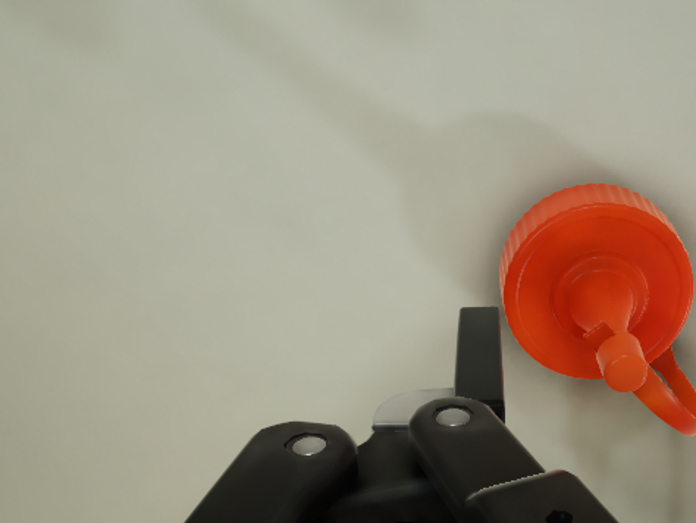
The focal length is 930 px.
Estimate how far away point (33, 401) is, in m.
0.229
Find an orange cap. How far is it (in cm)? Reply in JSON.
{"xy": [599, 259], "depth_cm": 19.3}
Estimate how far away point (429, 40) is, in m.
0.193
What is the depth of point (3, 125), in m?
0.201
